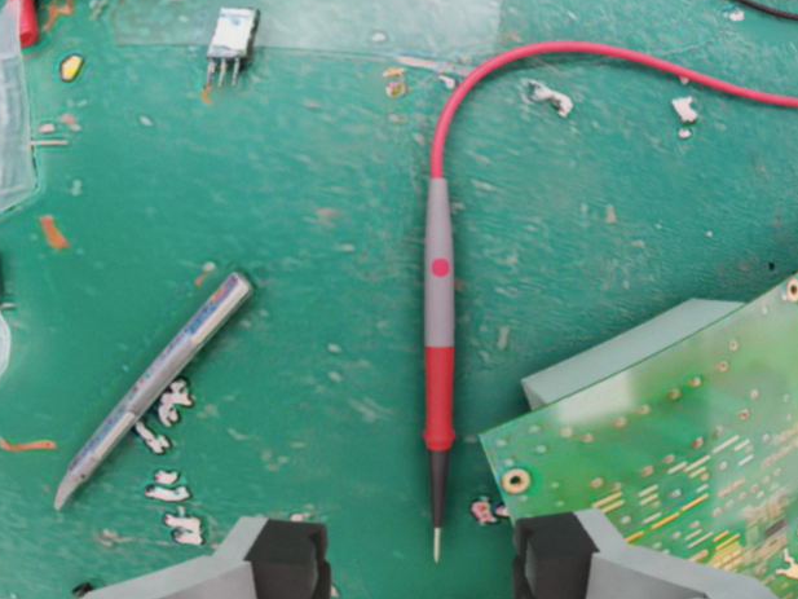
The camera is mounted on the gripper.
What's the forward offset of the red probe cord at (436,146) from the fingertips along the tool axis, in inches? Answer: I'd say 3 in.
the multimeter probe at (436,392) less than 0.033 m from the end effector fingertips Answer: no
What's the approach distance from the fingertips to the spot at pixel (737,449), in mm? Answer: Something like 51 mm.
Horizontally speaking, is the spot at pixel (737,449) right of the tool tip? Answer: yes
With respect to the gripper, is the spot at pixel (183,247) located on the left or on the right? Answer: I'd say left.
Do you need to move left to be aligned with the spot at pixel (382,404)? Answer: yes
